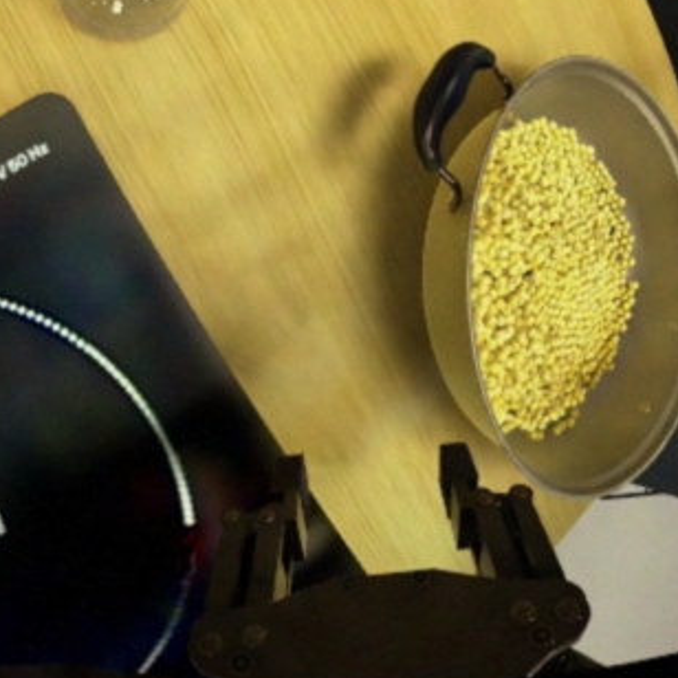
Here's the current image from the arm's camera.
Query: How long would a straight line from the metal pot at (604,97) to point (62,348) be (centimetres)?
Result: 36.0 centimetres.
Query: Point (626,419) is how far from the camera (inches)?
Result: 15.5 inches.
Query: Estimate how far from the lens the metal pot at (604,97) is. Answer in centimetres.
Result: 33.6 centimetres.
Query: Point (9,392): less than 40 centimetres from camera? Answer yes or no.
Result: Yes.
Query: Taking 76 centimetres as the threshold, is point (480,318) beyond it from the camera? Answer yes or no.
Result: No.
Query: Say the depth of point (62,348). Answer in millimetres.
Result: 196 millimetres.
